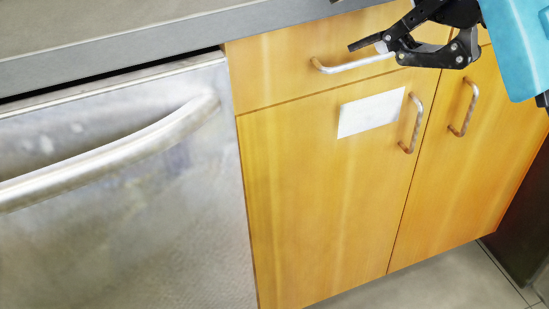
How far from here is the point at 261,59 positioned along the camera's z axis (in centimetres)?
52.2

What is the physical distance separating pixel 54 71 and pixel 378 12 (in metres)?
0.348

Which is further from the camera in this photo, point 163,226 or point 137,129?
point 163,226

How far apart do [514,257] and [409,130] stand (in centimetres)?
61.3

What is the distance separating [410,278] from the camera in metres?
1.175

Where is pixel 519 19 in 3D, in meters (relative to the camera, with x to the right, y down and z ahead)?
(0.121, -0.067, 0.232)

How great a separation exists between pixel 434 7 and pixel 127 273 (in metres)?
0.513

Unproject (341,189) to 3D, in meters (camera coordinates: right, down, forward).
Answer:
(0.108, 0.056, 0.758)

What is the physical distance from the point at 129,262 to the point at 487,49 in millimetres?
571

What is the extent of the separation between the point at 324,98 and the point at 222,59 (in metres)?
0.185

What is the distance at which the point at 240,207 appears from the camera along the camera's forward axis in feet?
2.087

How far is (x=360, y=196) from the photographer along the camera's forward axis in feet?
2.603

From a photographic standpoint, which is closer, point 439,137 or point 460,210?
point 439,137

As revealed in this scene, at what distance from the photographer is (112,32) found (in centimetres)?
41.4

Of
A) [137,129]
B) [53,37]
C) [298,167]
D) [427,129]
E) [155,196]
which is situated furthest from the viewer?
[427,129]

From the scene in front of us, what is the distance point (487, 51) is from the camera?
66.0cm

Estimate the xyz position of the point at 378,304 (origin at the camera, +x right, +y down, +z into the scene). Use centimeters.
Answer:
(24.9, 36.1, 113.0)

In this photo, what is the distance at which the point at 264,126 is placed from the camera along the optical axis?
0.595 m

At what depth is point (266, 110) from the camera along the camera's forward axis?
57.7 cm

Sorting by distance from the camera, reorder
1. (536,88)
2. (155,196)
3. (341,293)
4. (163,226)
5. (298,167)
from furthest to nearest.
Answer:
(341,293) → (298,167) → (163,226) → (155,196) → (536,88)

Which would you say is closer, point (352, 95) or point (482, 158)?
point (352, 95)

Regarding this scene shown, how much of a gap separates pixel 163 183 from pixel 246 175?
13.6cm

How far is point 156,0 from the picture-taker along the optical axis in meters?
0.450
